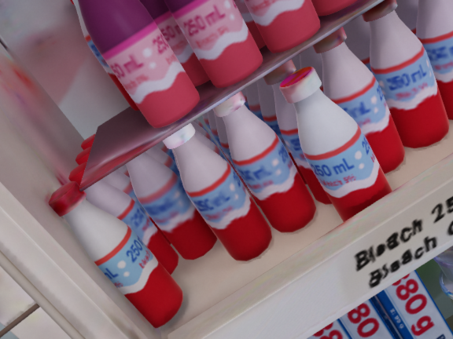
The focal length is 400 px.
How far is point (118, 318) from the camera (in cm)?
26.0
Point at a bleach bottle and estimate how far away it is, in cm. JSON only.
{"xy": [358, 171], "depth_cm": 29.7}
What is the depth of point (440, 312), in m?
0.559
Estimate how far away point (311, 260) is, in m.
0.279
